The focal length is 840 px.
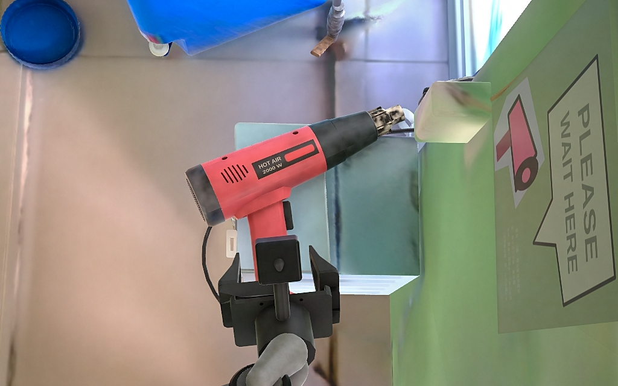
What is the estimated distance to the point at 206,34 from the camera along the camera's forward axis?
1267 millimetres

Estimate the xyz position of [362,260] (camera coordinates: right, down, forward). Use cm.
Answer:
(6.4, 8.1, 100.6)

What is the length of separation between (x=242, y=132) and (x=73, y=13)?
467mm

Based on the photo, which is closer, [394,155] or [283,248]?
[283,248]

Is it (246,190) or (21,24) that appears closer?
(246,190)

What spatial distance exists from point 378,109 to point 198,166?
0.742ft

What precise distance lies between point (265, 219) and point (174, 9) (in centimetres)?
36.6

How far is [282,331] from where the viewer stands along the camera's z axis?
0.810 m

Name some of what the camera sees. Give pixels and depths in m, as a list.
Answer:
- blue lid [55,26]: 1.330 m
- metal pipe [334,14]: 1.247 m
- black heat gun cord [205,270]: 1.215 m
- pipe lever [326,40]: 1.317 m
- red heat gun [218,192]: 0.934 m

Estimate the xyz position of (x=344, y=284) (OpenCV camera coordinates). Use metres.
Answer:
(0.048, 0.125, 1.150)

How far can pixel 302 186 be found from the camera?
1.009m

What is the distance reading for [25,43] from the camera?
4.318 feet

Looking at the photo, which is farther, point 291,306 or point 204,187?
point 204,187

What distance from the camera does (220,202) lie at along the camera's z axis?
0.937m

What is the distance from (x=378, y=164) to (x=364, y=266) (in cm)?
12.6

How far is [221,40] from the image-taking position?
4.307ft

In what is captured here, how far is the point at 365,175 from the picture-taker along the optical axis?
102.8 centimetres

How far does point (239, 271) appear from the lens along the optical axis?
920 mm
